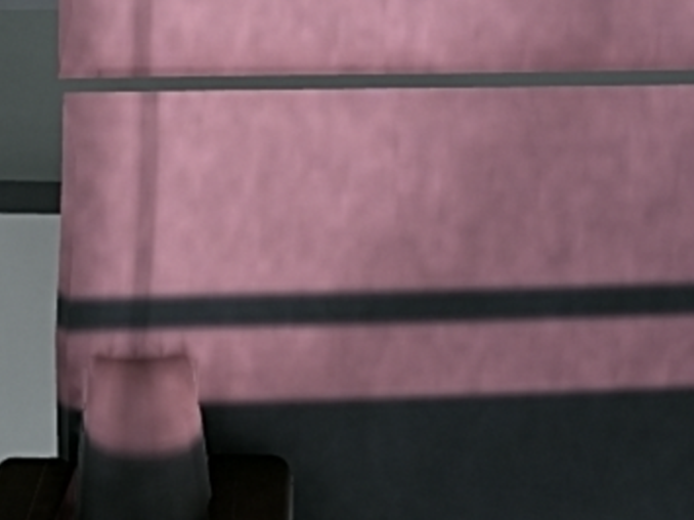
**Question:** What's the camera depth reading for pixel <530, 519>?
**Answer:** About 17.1 cm.

**Question:** How far back from the lens is pixel <673, 257>?
**Answer:** About 16.5 cm.

**Question:** I need the actual distance from pixel <434, 288> to pixel <522, 223>, not the on-screen one.
**Answer:** About 1.1 cm.

